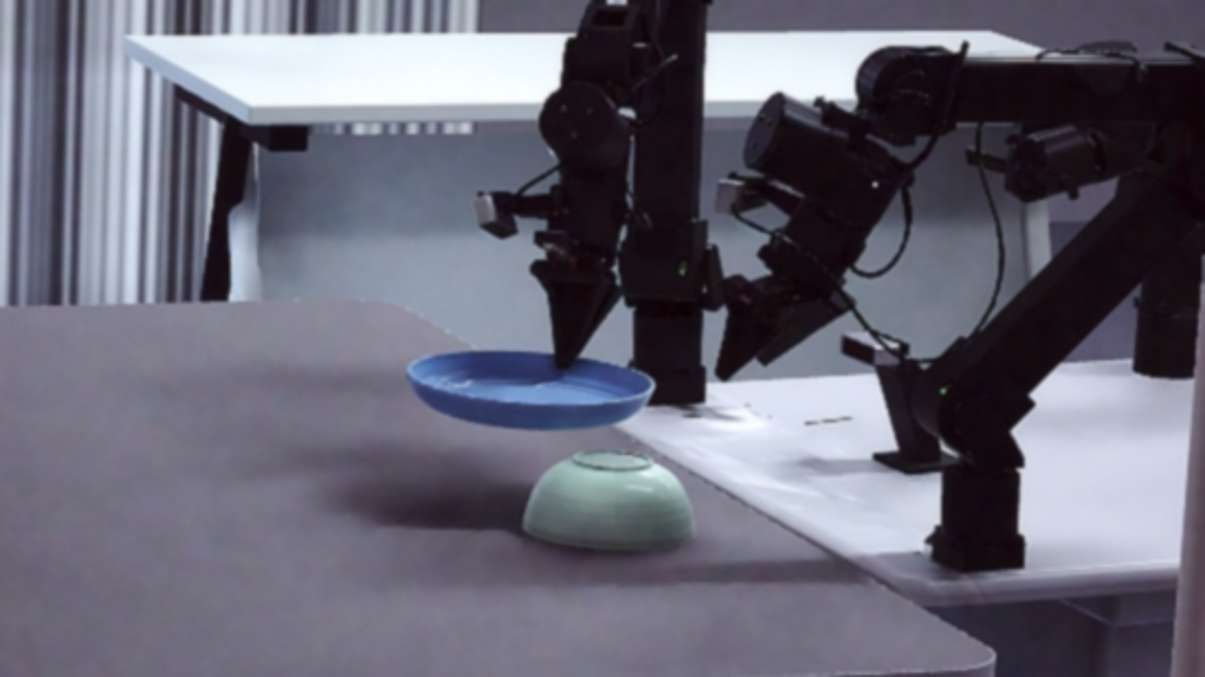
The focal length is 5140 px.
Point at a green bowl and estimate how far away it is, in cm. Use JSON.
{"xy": [572, 504], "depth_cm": 394.3}
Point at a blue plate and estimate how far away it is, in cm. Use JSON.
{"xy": [447, 383], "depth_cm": 411.7}
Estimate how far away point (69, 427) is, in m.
4.281
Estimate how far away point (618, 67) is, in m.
4.151
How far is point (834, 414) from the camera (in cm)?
444.6
